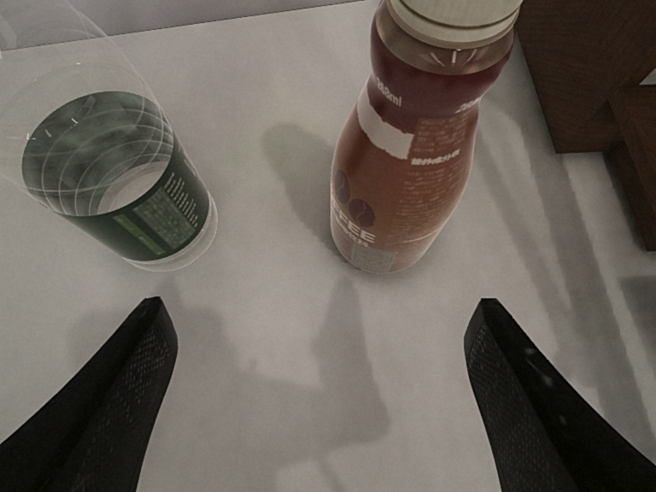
Q1. To grab the brown drink bottle seen at x=414, y=69, do I steer left or right?
[a] right
[b] left
A1. [a]

Q2. remaining gripper advance to the brown drink bottle seen at x=414, y=69?
[a] 3.0 centimeters
[b] 1.7 centimeters
[c] 0.9 centimeters
A2. [a]

Q3. Hey, is the spot at x=29, y=392 within 10 centimeters of your fingertips right now?
[a] Yes
[b] No
A3. [b]

